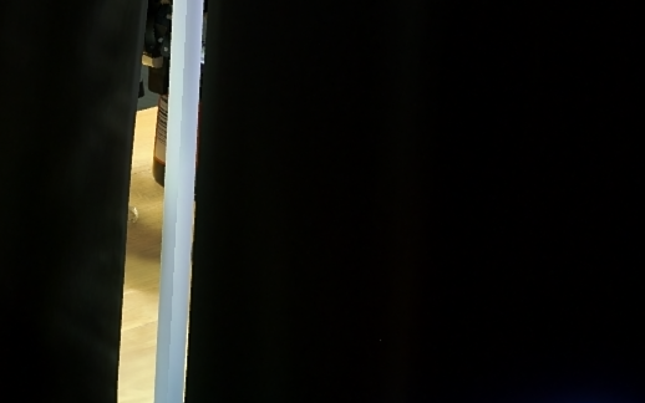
Given the surface at x=158, y=26 and the surface at x=340, y=93, the farther one from the lens is the surface at x=158, y=26.
Looking through the camera, the surface at x=25, y=393 is about 3.0 m away.
The surface at x=288, y=14 has a depth from the camera of 2.8 m.
In camera coordinates, the surface at x=605, y=14 has a depth of 3.1 m.
